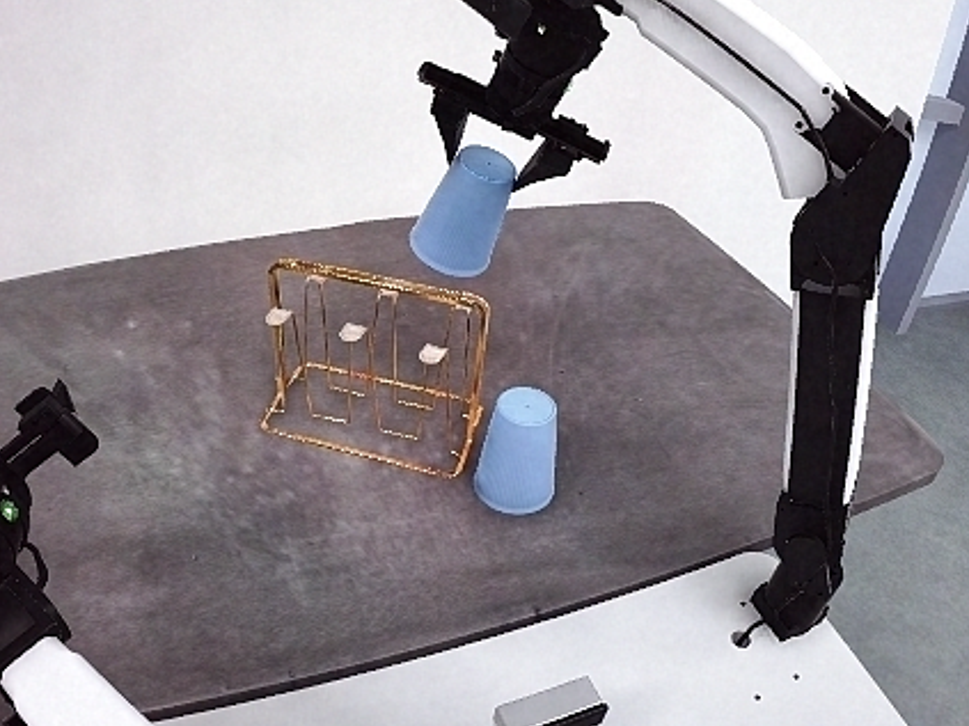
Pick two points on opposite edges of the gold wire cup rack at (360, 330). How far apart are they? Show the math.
Actual size ≈ 21.7 cm
Edge pixels: (275, 349), (478, 389)
Size in the image = √((478 − 275)² + (389 − 349)²) = 207 px
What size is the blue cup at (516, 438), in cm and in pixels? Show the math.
Actual size ≈ 12.7 cm
Edge pixels: (512, 514), (519, 387)
Size in the image = √((519 − 512)² + (514 − 387)²) = 127 px
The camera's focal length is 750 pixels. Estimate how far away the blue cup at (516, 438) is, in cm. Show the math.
Distance = focal length × actual size ÷ size in the image = 750 × 12.7 ÷ 127 = 75.0 cm
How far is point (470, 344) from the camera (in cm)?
95.3
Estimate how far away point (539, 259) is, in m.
1.148
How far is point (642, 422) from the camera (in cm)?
86.9
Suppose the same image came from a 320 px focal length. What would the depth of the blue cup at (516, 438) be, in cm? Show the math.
Distance = focal length × actual size ÷ size in the image = 320 × 12.7 ÷ 127 = 32.0 cm
